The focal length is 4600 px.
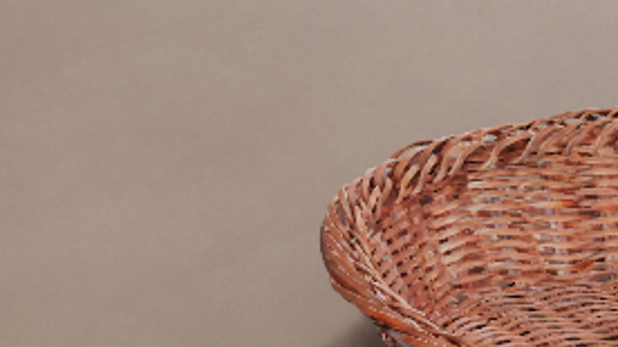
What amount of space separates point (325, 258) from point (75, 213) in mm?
188

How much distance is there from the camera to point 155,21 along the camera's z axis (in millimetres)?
2102

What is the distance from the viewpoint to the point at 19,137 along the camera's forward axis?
1980mm

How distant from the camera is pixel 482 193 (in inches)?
73.25

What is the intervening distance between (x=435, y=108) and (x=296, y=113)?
0.064m

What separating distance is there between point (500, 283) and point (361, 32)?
277 millimetres

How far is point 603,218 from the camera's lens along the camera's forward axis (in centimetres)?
189.1

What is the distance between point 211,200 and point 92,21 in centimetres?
18.1

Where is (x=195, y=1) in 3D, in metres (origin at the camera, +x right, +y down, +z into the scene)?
(-0.052, -0.080, 2.127)

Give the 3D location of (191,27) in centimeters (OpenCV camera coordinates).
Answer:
(-5.4, -6.6, 210.0)

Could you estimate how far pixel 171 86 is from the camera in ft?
6.698

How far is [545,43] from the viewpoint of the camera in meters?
2.123

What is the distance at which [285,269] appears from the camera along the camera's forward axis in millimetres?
1894

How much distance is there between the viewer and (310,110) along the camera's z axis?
6.670 feet

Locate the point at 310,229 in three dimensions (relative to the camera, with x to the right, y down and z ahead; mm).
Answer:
(0, 23, 1929)

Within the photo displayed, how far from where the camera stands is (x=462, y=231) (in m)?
1.860
